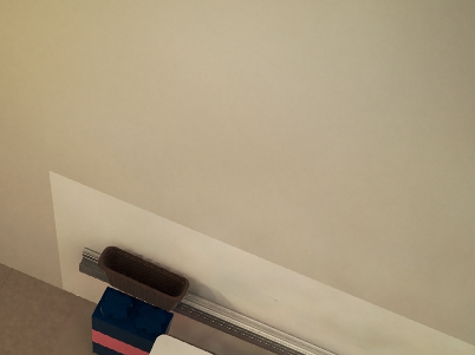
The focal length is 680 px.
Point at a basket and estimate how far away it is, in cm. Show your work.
Position in the image: (161, 289)
Edge pixels: (99, 259), (184, 298)
Size in pixels = sqrt((184 - 99)^2 + (298 - 259)^2) = 94 px
Actual size: about 35.6 cm
Depth = focal length * actual size / size in pixels = 680 * 35.6 / 94 = 257.5 cm
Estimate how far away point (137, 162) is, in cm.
212.3
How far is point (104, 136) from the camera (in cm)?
207.3
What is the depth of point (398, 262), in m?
2.056
